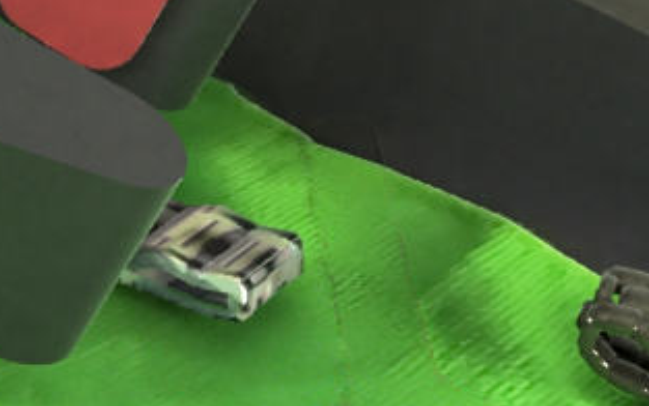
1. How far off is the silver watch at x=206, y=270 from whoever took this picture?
34.7 centimetres.
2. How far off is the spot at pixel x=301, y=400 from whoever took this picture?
33.8 centimetres.
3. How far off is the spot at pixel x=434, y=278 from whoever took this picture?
37.4 centimetres.
